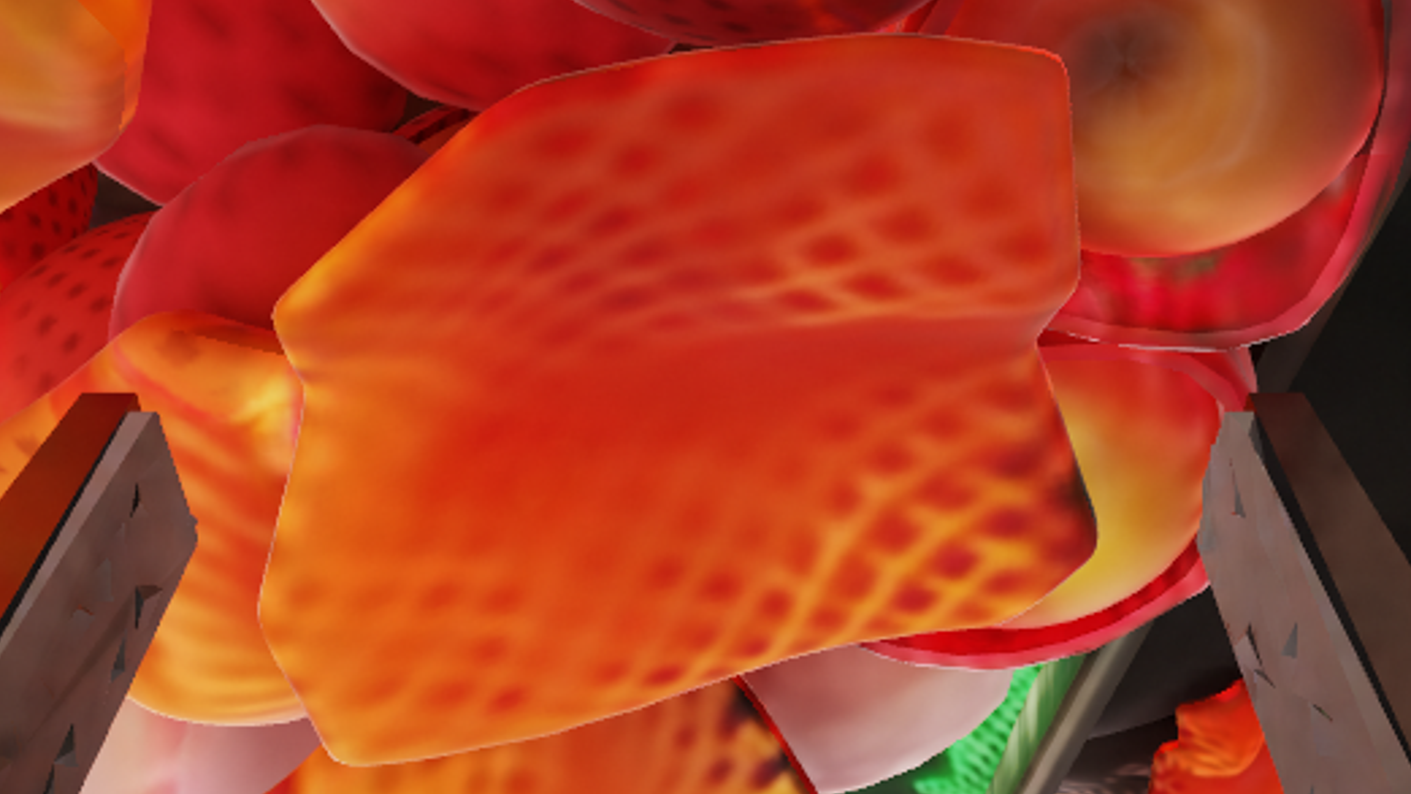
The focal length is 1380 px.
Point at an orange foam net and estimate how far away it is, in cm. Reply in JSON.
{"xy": [770, 378], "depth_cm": 16.8}
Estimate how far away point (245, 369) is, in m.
0.153
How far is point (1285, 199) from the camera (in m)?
0.186
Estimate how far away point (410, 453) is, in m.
0.152
